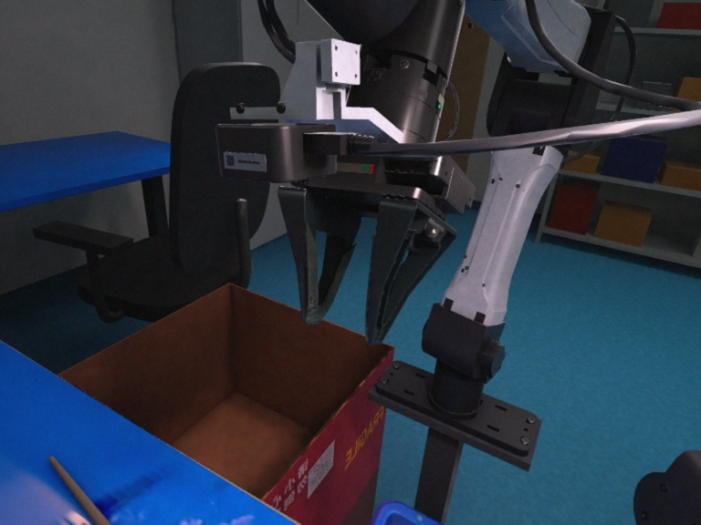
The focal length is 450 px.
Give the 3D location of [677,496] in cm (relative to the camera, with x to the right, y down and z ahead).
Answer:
(20.0, 14.3, 27.3)

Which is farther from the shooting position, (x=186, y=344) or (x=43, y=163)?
(x=43, y=163)

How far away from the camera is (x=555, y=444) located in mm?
1515

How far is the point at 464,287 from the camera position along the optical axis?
48.9 cm

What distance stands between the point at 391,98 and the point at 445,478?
21.26 inches

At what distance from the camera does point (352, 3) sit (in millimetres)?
207

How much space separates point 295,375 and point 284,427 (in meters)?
0.15

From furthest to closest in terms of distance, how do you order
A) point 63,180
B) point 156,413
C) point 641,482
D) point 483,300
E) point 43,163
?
point 43,163, point 63,180, point 156,413, point 483,300, point 641,482

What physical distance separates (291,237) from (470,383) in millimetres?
357

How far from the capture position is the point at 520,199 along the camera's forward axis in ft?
1.50

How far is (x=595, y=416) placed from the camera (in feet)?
5.39

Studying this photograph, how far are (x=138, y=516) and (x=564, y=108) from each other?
0.57 meters

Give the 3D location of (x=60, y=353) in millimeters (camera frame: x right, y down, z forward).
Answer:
(-1153, 361, 1774)

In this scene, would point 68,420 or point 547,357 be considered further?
point 547,357

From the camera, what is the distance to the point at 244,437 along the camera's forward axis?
3.443 ft

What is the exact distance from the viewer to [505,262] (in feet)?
1.54

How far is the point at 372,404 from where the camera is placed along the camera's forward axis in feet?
2.77

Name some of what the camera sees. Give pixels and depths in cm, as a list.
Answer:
- thin brown rod (81,495): 44.6 cm
